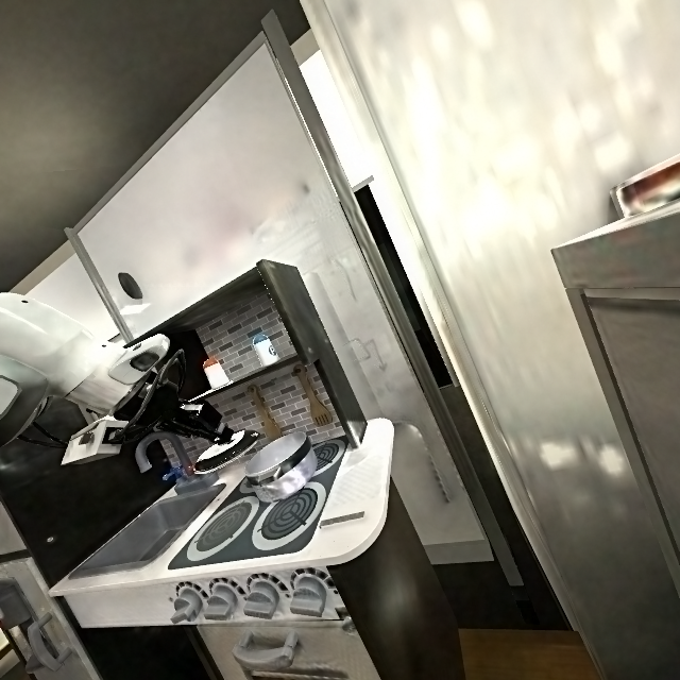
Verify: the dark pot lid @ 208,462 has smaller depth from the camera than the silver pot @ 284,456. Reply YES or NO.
YES
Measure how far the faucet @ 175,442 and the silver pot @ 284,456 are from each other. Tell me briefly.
Straight-line distance, the faucet @ 175,442 to the silver pot @ 284,456: 299 millimeters.
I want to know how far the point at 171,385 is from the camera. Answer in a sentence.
The camera is separated from the point at 171,385 by 394 millimeters.
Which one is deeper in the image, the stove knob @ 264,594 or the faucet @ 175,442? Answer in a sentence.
Measured from the camera, the farther of the faucet @ 175,442 and the stove knob @ 264,594 is the faucet.
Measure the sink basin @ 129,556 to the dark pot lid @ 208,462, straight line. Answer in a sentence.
The direct distance between the sink basin @ 129,556 and the dark pot lid @ 208,462 works out to 381 millimeters.
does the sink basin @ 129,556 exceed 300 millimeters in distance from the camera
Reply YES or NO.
YES
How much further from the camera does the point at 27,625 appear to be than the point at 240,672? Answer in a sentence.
The depth offset of the point at 27,625 relative to the point at 240,672 is 150 millimeters.
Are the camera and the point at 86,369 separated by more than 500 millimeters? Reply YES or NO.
NO
